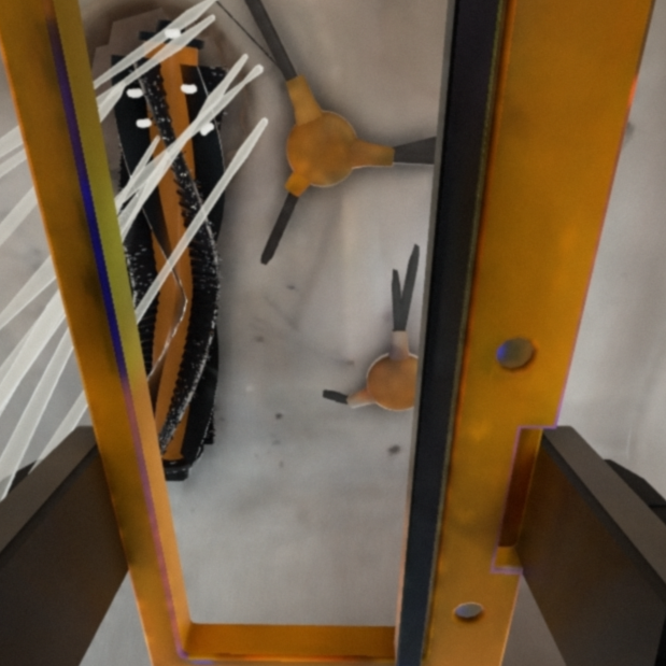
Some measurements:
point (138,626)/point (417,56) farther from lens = Point (138,626).
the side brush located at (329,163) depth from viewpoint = 7.4 inches.
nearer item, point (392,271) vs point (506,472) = Point (506,472).
